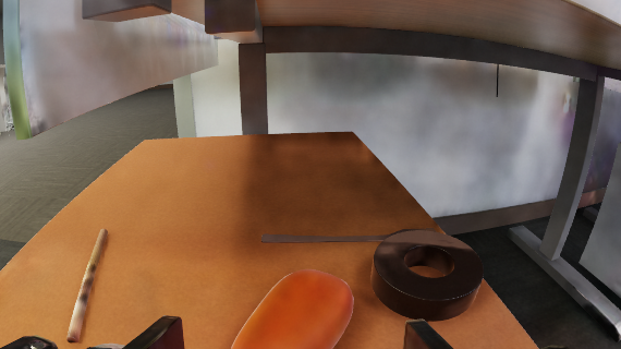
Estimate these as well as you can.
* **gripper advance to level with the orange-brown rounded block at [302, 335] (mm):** 20
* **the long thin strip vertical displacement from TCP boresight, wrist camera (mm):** up 21
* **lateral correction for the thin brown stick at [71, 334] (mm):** left 132
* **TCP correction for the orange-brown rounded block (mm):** right 3 / down 10
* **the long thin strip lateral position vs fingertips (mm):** right 48
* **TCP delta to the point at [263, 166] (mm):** left 49 / up 93 / forward 282
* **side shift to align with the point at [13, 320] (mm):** left 192
